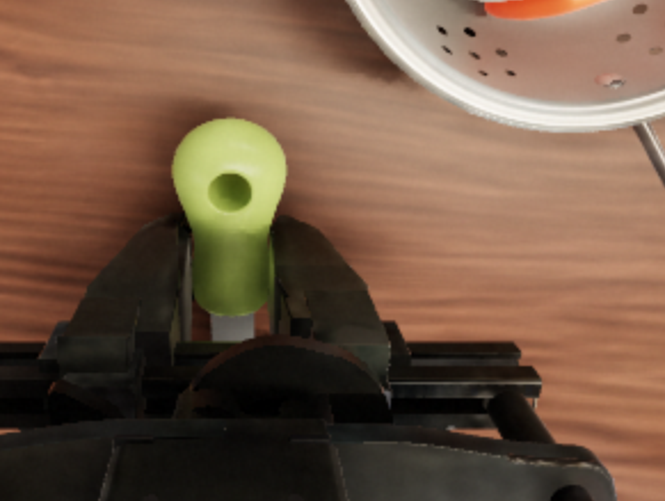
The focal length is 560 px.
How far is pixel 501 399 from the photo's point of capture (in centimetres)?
9.8

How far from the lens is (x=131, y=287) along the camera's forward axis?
9.7 centimetres

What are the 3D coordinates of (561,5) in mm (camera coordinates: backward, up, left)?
(-93, 41, -36)

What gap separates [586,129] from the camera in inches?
4.12

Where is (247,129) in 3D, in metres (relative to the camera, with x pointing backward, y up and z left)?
(-0.108, 0.025, 0.018)

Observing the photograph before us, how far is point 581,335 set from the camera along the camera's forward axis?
174mm

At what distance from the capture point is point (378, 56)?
12.9cm

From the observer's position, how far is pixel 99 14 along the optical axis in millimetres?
113

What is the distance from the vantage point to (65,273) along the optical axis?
0.139 m

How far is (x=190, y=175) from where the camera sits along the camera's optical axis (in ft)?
0.350

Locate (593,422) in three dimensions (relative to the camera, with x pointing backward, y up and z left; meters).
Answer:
(-0.188, -0.046, -0.072)

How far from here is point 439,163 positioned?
5.67 inches

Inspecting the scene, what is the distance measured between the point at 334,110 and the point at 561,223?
0.067 meters

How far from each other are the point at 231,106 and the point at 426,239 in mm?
61

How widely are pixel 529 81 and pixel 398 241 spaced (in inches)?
2.20

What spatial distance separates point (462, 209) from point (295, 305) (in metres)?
0.071
